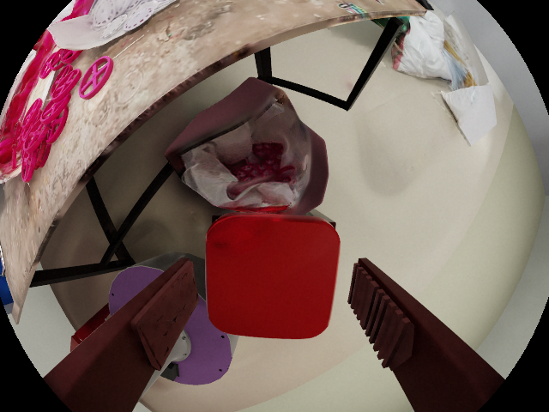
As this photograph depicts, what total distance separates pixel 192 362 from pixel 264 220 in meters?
0.650

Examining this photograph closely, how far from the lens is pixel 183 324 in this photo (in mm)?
60

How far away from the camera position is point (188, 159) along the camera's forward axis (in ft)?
1.449

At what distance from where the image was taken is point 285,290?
0.392 m

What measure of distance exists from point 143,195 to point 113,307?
49.6cm

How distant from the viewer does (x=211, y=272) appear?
396mm

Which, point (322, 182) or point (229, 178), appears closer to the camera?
point (322, 182)

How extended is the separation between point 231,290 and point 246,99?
47.7 centimetres

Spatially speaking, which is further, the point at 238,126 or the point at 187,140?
the point at 238,126

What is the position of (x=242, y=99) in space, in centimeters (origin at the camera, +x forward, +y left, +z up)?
(48.4, 8.7, 28.8)

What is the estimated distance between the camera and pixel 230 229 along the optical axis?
15.58 inches

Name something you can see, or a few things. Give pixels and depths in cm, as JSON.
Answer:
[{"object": "magenta wheel", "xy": [108, 71], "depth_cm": 14.1}, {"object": "red stool", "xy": [249, 268], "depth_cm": 39.4}]

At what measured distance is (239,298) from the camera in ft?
1.292

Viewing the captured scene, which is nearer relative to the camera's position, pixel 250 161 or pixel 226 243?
pixel 226 243

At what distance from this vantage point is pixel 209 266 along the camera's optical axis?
0.396 m

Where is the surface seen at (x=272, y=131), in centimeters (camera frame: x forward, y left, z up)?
(57.5, 0.6, 22.5)

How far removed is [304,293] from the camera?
0.391 meters

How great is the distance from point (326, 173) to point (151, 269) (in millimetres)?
613
